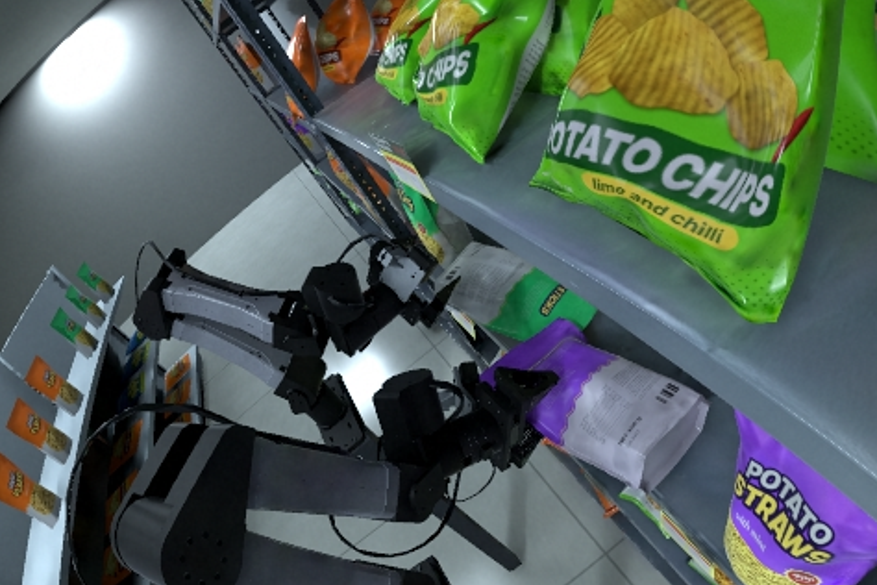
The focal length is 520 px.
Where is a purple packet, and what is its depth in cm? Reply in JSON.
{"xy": [661, 421], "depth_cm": 53.2}
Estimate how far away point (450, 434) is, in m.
0.575
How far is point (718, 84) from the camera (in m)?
0.207
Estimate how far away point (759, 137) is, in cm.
19.1
